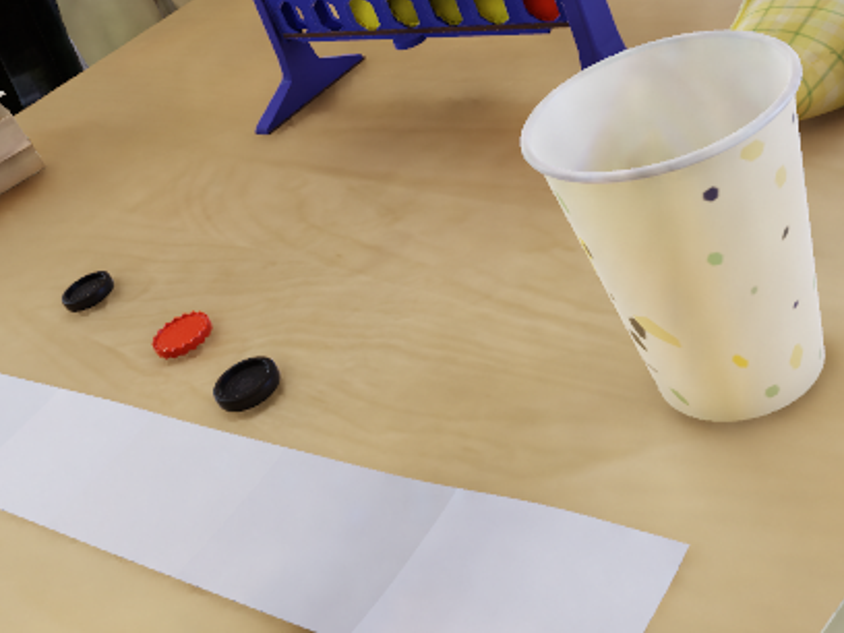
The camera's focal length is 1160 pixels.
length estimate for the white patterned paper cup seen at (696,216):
12.9 cm
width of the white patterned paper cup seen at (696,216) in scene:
7.2 cm
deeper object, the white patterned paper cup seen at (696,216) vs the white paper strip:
The white paper strip
